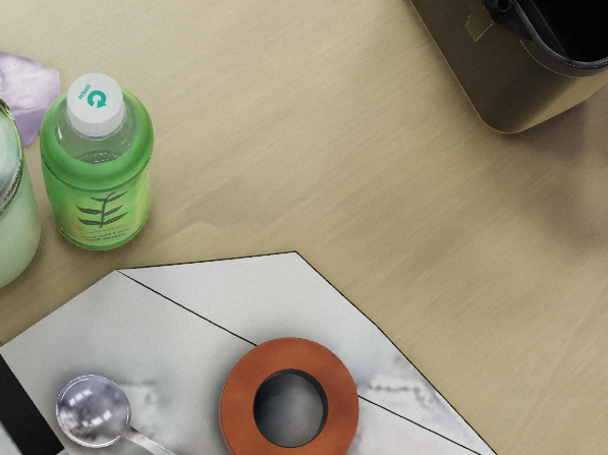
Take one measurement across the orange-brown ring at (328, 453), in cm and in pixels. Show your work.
Real span ≈ 9.2 cm
Opposite edges: (219, 410), (359, 410)
Span in the image = 359 - 219 = 140 px
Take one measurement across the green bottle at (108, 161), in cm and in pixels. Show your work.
Real span ≈ 6.3 cm
Opposite edges: (40, 161), (151, 161)
Span in the image = 151 - 40 = 111 px
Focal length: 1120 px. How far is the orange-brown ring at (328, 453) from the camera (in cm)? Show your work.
Distance = focal length × real span / span in the image = 1120 × 9.2 / 140 = 73.6 cm
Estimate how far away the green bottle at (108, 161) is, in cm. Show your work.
Distance = focal length × real span / span in the image = 1120 × 6.3 / 111 = 63.6 cm
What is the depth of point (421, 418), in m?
0.759
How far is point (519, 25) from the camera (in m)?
0.705
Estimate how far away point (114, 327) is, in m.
0.748
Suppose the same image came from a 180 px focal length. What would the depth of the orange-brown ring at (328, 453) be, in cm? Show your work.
Distance = focal length × real span / span in the image = 180 × 9.2 / 140 = 11.8 cm
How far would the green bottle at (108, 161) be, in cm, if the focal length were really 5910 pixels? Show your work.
Distance = focal length × real span / span in the image = 5910 × 6.3 / 111 = 335.4 cm
